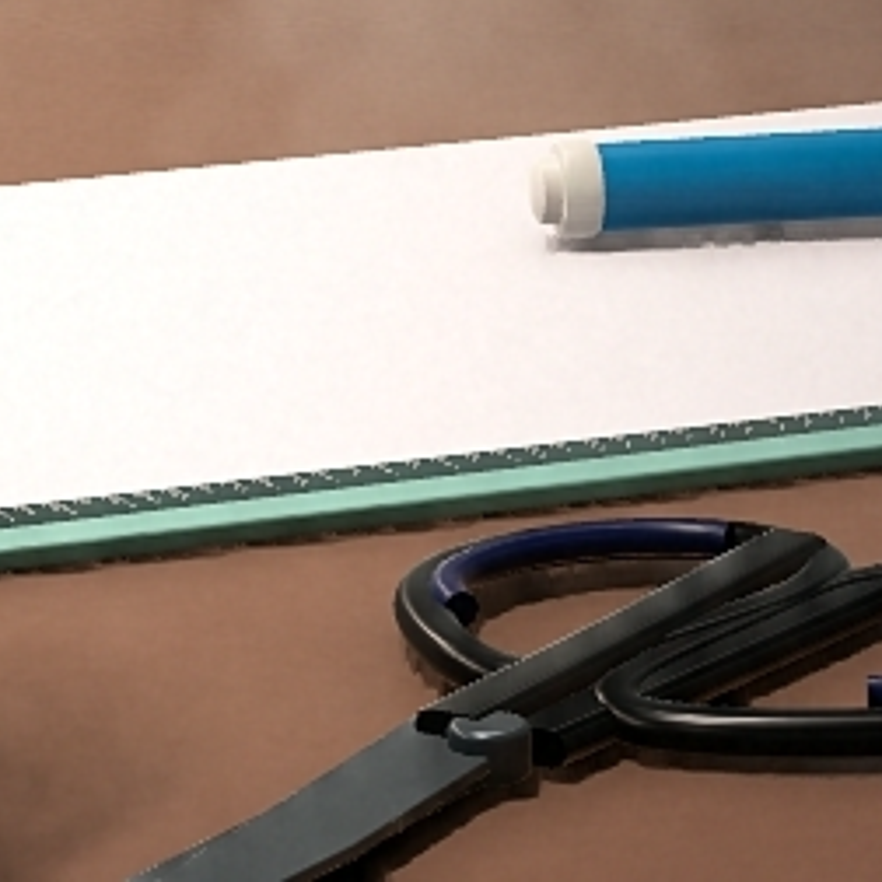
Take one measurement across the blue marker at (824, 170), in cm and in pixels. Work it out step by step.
Real size ~ 1.4 cm
Edges: (822, 130), (827, 220)
Size in pixels = sqrt((827 - 822)**2 + (220 - 130)**2) = 90 px
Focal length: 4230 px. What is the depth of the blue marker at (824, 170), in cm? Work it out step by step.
Distance = focal length * real size / size in pixels = 4230 * 1.4 / 90 = 65.8 cm
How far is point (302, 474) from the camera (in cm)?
53.4
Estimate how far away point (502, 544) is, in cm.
49.4
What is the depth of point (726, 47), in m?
0.898
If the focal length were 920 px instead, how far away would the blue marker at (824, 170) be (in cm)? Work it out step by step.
Distance = focal length * real size / size in pixels = 920 * 1.4 / 90 = 14.3 cm
